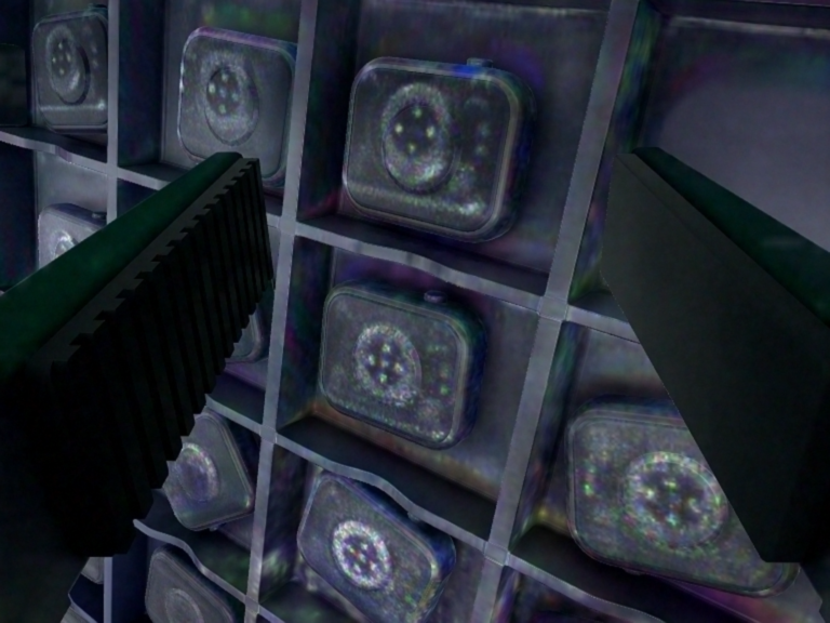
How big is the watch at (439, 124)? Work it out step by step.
Actual span ≈ 3.8 cm
Edge pixels: (420, 230), (451, 63)
Apparent span = sqrt((451 - 420)^2 + (230 - 63)^2) = 170 px
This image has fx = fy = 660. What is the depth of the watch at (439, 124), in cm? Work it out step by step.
Depth = focal length * actual span / apparent span = 660 * 3.8 / 170 = 14.8 cm
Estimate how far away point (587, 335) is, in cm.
15.3
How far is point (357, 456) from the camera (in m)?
0.187
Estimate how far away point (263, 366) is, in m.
0.214
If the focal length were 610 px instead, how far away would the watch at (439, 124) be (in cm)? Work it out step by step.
Depth = focal length * actual span / apparent span = 610 * 3.8 / 170 = 13.6 cm
